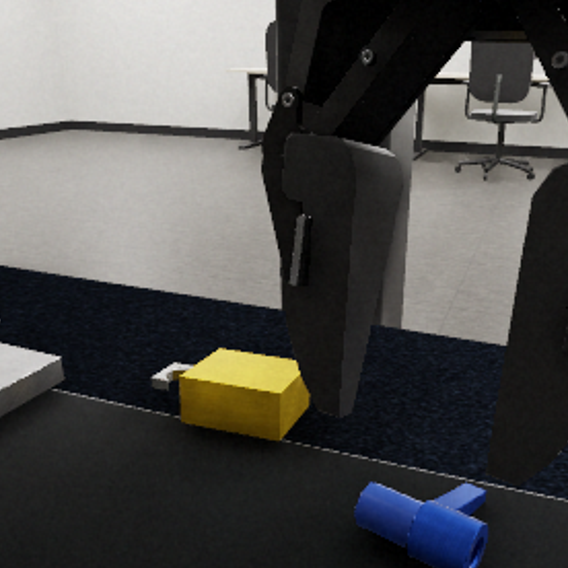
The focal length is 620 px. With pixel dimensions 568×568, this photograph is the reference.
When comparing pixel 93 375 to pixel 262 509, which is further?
pixel 93 375

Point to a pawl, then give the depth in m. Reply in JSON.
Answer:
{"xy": [449, 544], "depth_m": 0.169}

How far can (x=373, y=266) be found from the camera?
0.194 metres

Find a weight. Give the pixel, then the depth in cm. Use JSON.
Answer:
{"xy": [270, 398], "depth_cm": 24.0}

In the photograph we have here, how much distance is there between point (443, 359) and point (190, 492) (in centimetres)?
15.8

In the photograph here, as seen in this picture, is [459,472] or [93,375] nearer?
[459,472]

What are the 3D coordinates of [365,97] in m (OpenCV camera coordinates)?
(0.023, -0.051, 0.176)

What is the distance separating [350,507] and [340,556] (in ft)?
0.077

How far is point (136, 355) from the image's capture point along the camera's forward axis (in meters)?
0.330

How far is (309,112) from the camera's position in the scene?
78.9 centimetres

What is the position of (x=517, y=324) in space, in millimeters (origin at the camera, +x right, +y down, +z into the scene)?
(59, 10, 153)

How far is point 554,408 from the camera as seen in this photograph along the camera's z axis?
150mm

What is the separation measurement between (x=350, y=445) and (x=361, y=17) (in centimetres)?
15.4

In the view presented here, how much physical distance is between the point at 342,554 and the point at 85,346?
0.204 metres

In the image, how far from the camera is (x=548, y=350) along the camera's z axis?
0.149 metres

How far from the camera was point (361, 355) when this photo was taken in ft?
0.653

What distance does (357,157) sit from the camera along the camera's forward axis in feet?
0.584

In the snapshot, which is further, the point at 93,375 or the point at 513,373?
the point at 93,375

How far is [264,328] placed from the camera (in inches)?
14.20
